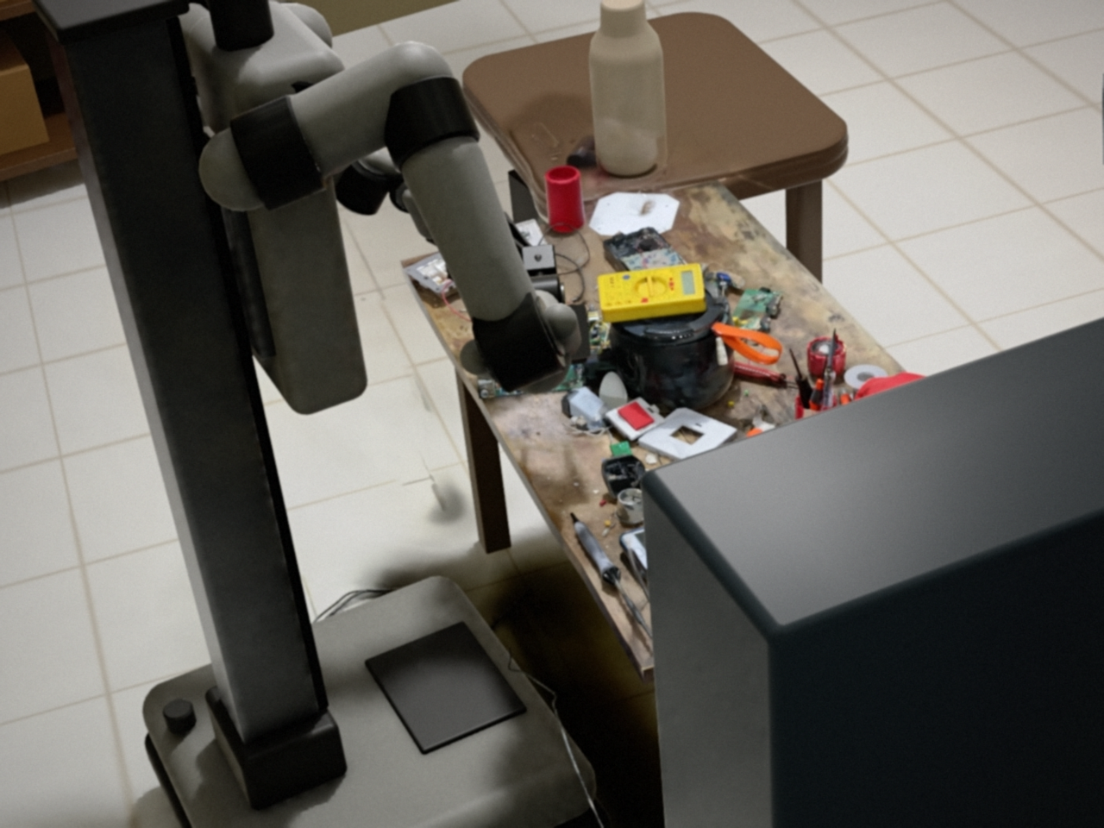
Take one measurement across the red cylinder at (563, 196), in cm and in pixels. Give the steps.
Physical size: about 8.8 cm
Opposite edges: (560, 165), (567, 224)
Apparent size = sqrt((567 - 560)^2 + (224 - 165)^2) = 59 px
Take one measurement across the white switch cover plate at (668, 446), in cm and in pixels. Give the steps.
Physical size: about 10.3 cm
Opposite edges: (640, 446), (717, 421)
Apparent size = sqrt((717 - 640)^2 + (446 - 421)^2) = 81 px
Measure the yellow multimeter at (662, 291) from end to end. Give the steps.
Physical size: about 13.2 cm
Opposite edges: (599, 299), (703, 287)
Apparent size = sqrt((703 - 599)^2 + (299 - 287)^2) = 105 px
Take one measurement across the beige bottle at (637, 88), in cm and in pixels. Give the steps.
Physical size: about 11.2 cm
Opposite edges: (591, 91), (664, 87)
Apparent size = sqrt((664 - 591)^2 + (91 - 87)^2) = 73 px
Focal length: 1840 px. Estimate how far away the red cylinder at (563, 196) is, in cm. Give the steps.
Depth = focal length * physical size / apparent size = 1840 * 8.8 / 59 = 274.4 cm
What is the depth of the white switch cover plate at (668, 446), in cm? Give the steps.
Depth = focal length * physical size / apparent size = 1840 * 10.3 / 81 = 234.0 cm
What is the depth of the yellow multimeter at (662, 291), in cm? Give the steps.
Depth = focal length * physical size / apparent size = 1840 * 13.2 / 105 = 231.3 cm
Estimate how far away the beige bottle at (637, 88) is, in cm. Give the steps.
Depth = focal length * physical size / apparent size = 1840 * 11.2 / 73 = 282.3 cm
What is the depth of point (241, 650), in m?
2.168
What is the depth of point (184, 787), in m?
2.341
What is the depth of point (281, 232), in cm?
187.3
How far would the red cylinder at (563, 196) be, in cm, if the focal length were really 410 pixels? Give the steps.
Depth = focal length * physical size / apparent size = 410 * 8.8 / 59 = 61.2 cm
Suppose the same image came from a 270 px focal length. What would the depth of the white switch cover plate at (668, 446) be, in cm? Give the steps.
Depth = focal length * physical size / apparent size = 270 * 10.3 / 81 = 34.3 cm
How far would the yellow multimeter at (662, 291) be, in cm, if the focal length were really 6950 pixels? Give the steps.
Depth = focal length * physical size / apparent size = 6950 * 13.2 / 105 = 873.7 cm
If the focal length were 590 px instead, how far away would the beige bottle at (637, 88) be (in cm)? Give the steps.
Depth = focal length * physical size / apparent size = 590 * 11.2 / 73 = 90.5 cm
